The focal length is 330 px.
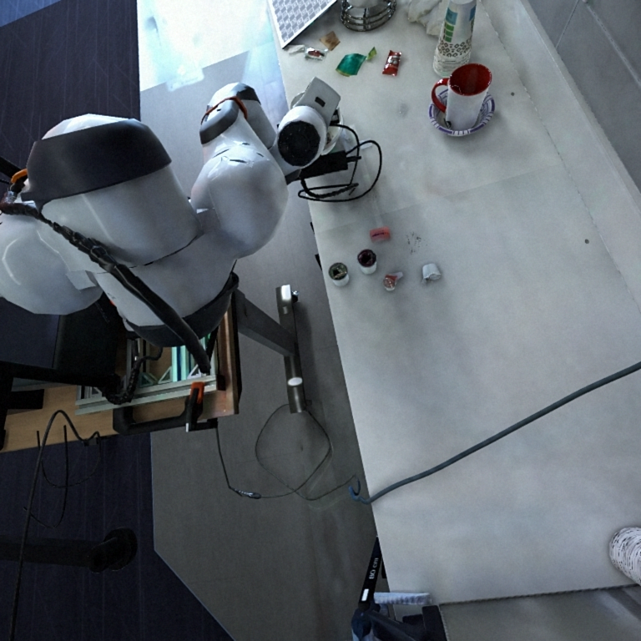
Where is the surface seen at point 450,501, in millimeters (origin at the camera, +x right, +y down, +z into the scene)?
(246, 343, 624)

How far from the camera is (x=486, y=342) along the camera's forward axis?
2.245 feet

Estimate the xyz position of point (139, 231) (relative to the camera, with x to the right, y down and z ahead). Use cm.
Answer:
(-14.8, -7.3, 27.0)

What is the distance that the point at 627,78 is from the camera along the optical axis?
56.6 cm

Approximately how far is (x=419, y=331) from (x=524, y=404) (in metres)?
0.24

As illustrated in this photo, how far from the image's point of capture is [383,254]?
0.78 metres

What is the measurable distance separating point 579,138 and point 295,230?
135.8 centimetres

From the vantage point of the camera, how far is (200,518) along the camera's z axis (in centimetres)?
154.8

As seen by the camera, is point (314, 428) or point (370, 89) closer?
point (370, 89)

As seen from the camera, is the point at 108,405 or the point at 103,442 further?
the point at 103,442

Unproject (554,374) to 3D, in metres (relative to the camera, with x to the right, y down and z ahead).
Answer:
(0.458, 0.105, 0.643)

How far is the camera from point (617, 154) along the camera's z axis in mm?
623

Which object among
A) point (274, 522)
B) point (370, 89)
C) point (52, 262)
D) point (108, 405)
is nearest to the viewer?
point (52, 262)

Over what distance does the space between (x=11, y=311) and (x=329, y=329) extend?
1.18 meters

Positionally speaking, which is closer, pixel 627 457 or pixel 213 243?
pixel 213 243

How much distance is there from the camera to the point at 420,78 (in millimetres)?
894

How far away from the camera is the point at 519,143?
78.4cm

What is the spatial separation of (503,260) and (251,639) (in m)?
1.75

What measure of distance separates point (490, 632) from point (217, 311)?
2.021ft

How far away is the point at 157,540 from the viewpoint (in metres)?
1.56

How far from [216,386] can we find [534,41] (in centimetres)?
107.2

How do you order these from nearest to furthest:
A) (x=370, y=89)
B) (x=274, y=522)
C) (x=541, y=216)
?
1. (x=541, y=216)
2. (x=370, y=89)
3. (x=274, y=522)

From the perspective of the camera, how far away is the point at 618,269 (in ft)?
2.19
